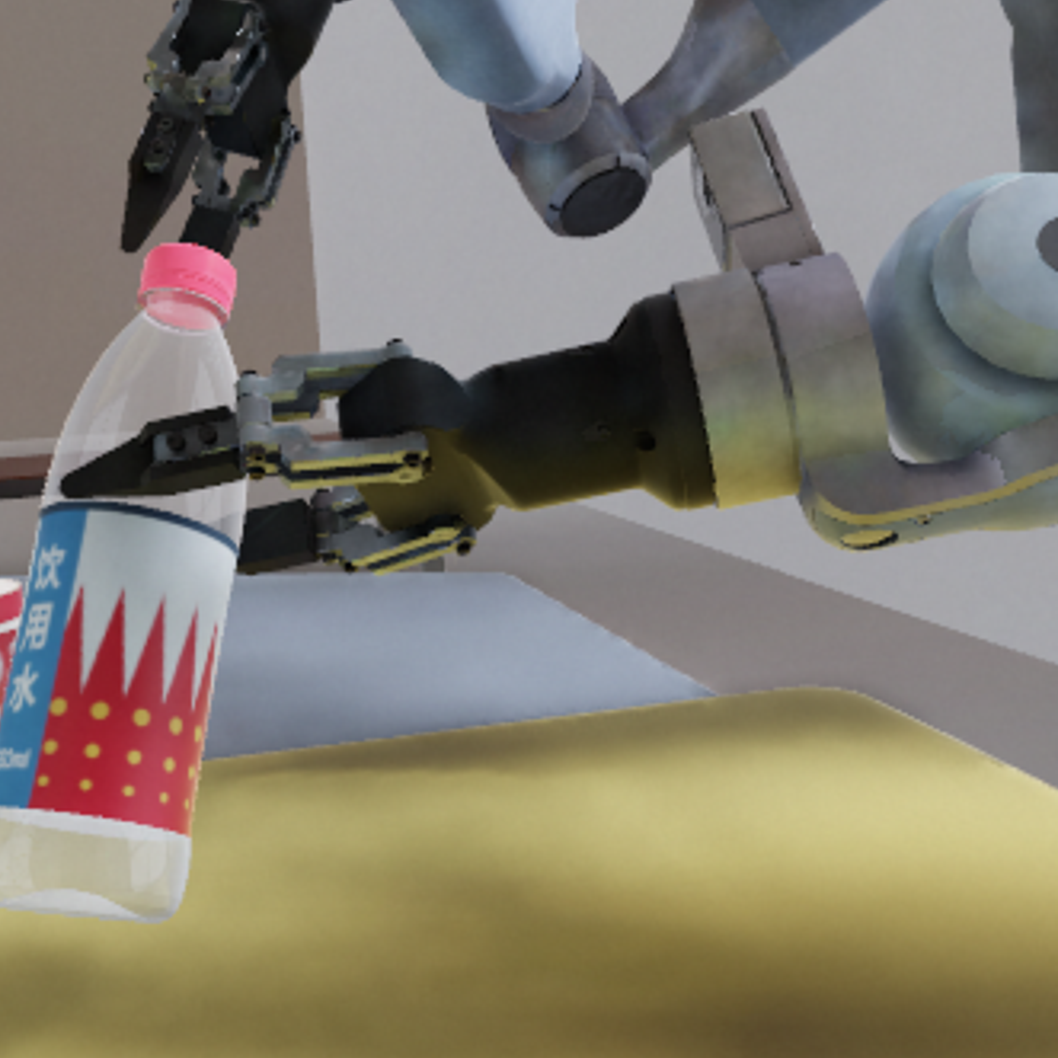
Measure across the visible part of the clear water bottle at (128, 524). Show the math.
True size ≈ 20.8 cm
Opposite edges: (67, 916), (166, 287)
Apparent size = √((166 - 67)² + (916 - 287)²) = 637 px
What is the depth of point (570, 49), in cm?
87.5
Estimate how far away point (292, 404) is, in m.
0.420
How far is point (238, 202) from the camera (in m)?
0.635
